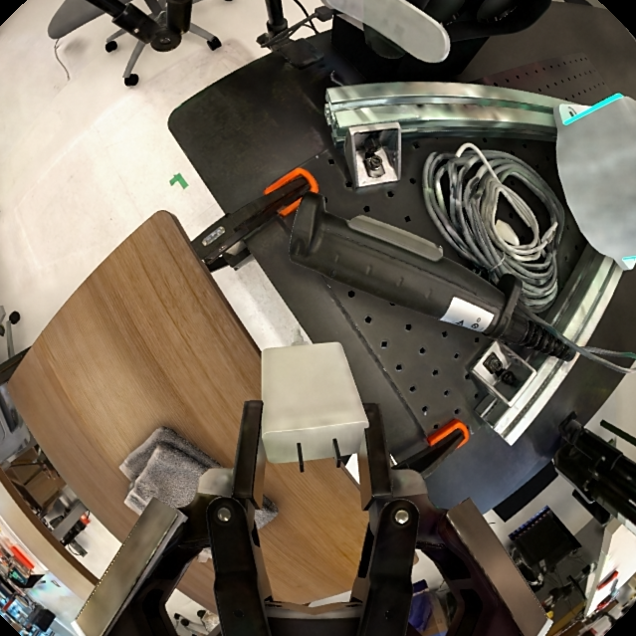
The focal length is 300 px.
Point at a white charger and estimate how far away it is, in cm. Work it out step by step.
Position in the image: (292, 378)
Opposite edges: (262, 398), (360, 398)
Span in pixels = 360 - 262 = 98 px
Real span: about 3.6 cm
Distance from the camera = focal length * real span / span in pixels = 300 * 3.6 / 98 = 11.0 cm
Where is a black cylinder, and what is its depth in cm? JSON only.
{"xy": [423, 279], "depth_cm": 18.8}
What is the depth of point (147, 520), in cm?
6.1
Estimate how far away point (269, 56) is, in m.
0.21
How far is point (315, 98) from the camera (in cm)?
22.4
